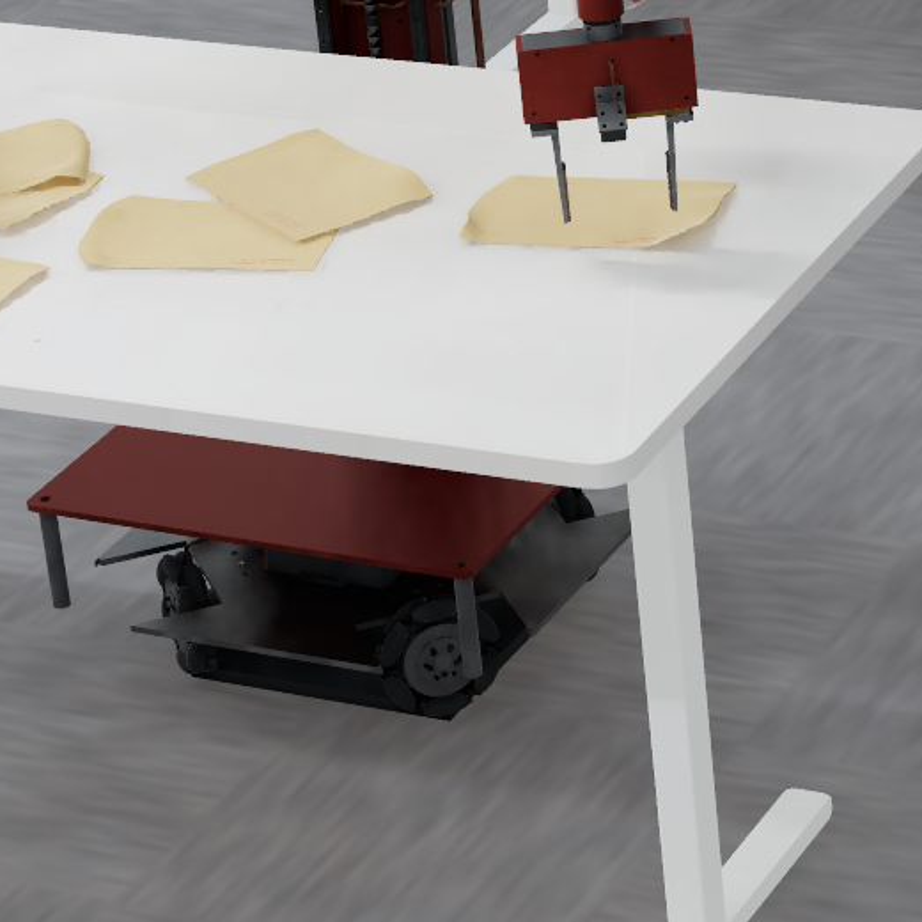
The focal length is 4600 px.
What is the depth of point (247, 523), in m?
5.04
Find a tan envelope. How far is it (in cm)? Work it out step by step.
Location: (126, 247)
Endpoints: (87, 231), (334, 234)
Apparent span = √((334 − 87)² + (234 − 231)²) = 247 px
Real span ≈ 24.7 cm
Depth = focal length × real span / apparent span = 4600 × 24.7 / 247 = 460.0 cm
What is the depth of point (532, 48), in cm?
424.0
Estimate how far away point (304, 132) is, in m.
4.67
